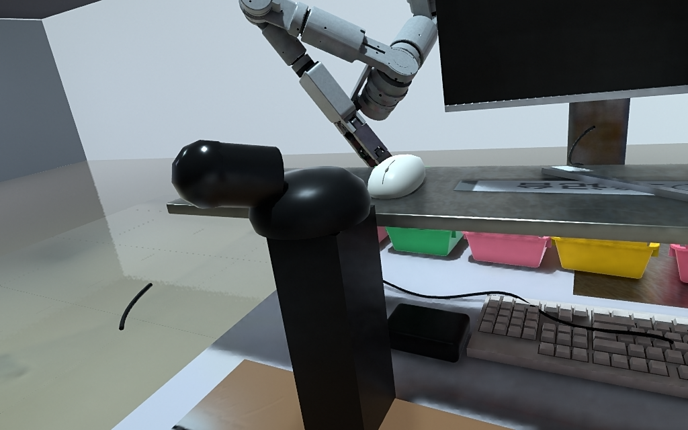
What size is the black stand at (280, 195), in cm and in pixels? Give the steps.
True size ≈ 17.0 cm
Opposite edges: (174, 161), (362, 221)
Size in pixels = √((362 − 174)² + (221 − 161)²) = 197 px
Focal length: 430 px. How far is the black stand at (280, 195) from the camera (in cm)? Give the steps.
Depth = focal length × true size ÷ size in pixels = 430 × 17.0 ÷ 197 = 37.1 cm
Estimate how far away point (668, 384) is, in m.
0.479
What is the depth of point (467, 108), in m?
0.487
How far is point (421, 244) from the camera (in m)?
0.892
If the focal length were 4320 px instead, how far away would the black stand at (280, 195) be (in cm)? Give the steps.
Depth = focal length × true size ÷ size in pixels = 4320 × 17.0 ÷ 197 = 372.8 cm
